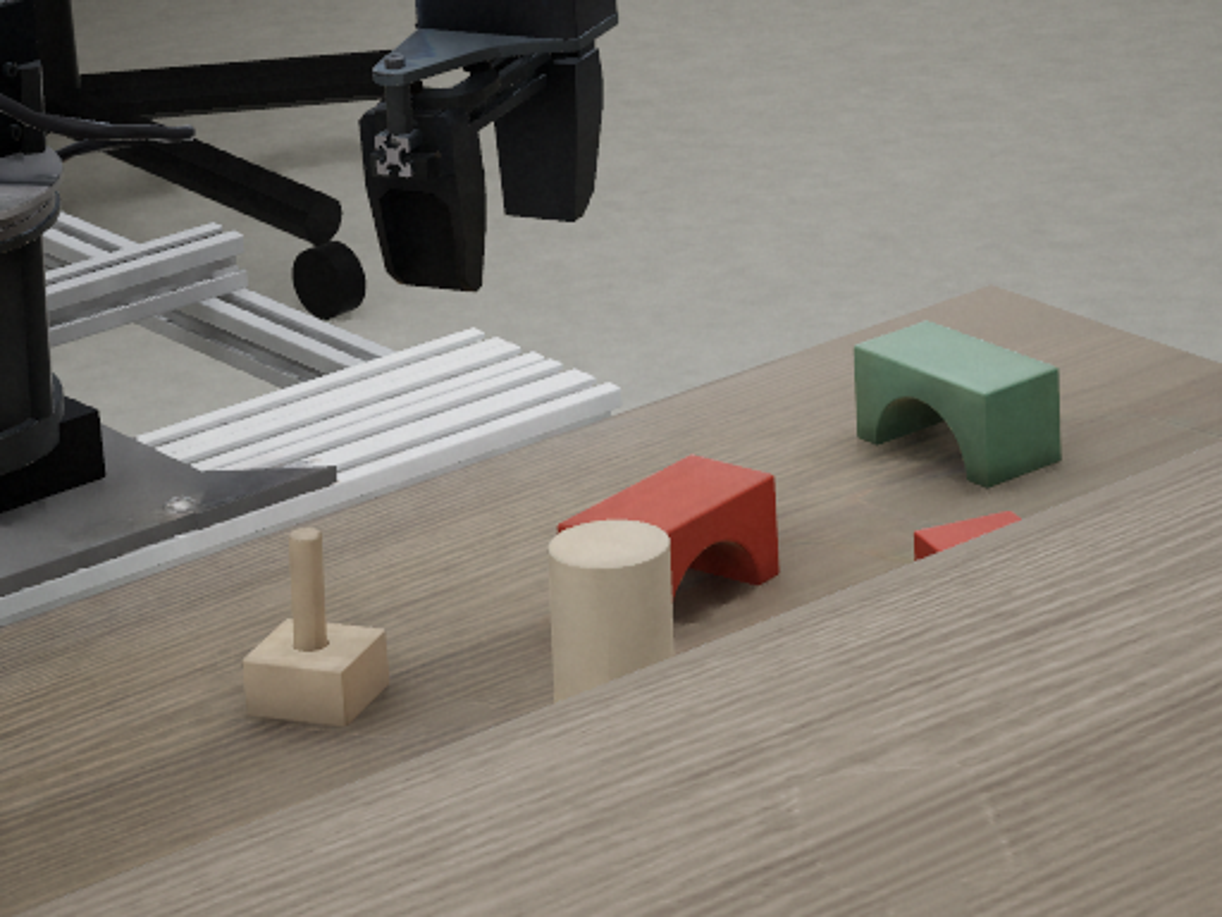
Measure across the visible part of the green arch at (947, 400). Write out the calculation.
Physical span ≈ 6.8 cm
Edge pixels: (854, 367), (1061, 442)
Span in the image = √((1061 − 854)² + (442 − 367)²) = 220 px
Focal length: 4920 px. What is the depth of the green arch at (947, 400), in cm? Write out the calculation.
Distance = focal length × physical span / span in the image = 4920 × 6.8 / 220 = 152.1 cm
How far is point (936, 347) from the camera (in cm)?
147.5
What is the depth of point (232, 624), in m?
1.391
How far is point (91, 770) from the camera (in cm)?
130.7
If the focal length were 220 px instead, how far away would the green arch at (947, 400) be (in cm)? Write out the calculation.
Distance = focal length × physical span / span in the image = 220 × 6.8 / 220 = 6.8 cm
